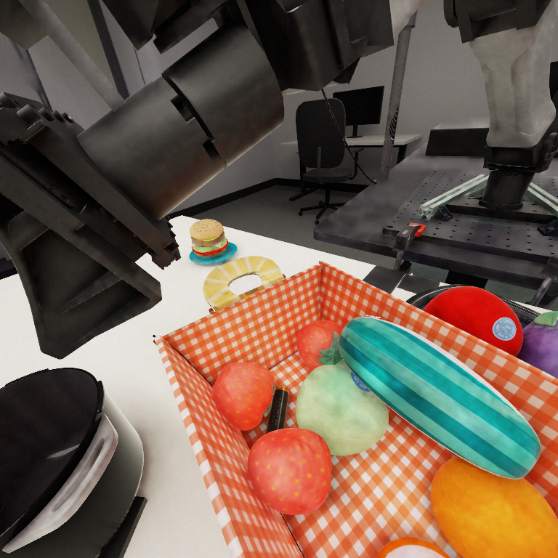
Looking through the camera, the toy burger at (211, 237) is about 480 mm away.
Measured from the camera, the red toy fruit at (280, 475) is 144 mm away.
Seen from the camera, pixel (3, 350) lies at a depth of 332 mm.
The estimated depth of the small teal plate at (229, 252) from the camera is 518 mm.
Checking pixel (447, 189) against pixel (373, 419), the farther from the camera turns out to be pixel (447, 189).
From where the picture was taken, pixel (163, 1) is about 104 mm away.
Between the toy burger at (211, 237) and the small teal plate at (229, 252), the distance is 54 mm.
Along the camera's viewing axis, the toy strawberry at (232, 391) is 194 mm out.
